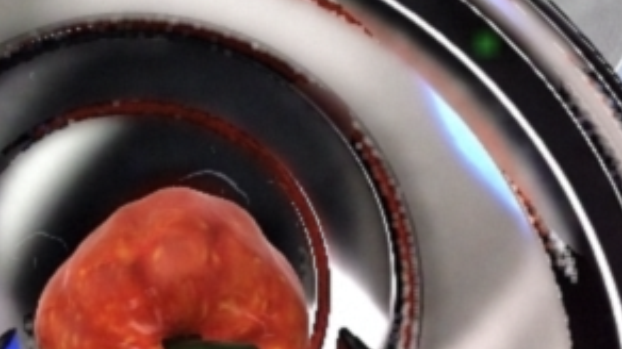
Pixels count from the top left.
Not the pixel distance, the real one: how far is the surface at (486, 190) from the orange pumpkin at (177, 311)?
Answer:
Roughly 76 millimeters in a straight line.
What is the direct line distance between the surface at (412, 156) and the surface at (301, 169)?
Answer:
39 millimeters or so.
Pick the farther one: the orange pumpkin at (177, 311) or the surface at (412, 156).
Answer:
The surface at (412, 156) lies farther out.
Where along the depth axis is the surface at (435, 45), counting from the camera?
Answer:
Its depth is about 103 millimeters.
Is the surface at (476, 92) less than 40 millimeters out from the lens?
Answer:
no
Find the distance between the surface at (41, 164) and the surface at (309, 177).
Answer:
approx 93 millimeters
